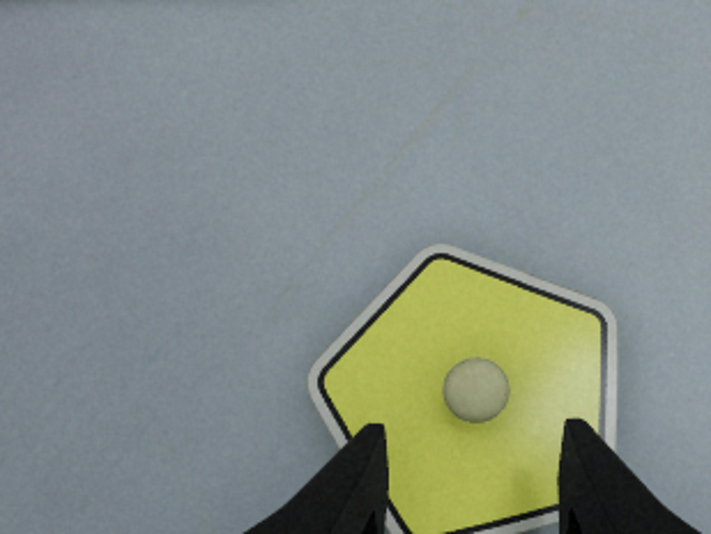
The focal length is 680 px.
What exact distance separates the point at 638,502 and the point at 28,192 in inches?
6.89

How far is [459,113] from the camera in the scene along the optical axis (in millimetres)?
168

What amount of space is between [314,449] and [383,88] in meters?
0.093

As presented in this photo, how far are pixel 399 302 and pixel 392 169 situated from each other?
3.6 centimetres

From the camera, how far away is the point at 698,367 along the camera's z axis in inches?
5.35

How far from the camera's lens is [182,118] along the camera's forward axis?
18.1 cm

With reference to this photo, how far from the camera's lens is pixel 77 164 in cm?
18.2

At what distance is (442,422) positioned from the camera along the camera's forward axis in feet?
0.456

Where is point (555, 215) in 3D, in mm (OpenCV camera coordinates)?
(47, -12, 154)

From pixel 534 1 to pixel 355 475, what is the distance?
0.146 m

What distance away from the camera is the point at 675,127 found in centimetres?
15.7

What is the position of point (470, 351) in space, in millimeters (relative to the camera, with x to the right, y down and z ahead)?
(24, 18, 143)

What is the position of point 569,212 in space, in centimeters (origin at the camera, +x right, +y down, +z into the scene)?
(5.0, -1.2, 15.4)

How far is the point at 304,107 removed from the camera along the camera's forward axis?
17.6cm

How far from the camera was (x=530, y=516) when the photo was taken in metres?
0.129

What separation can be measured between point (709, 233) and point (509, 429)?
68mm

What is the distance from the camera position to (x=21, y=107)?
0.194m

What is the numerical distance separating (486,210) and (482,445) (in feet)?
0.182
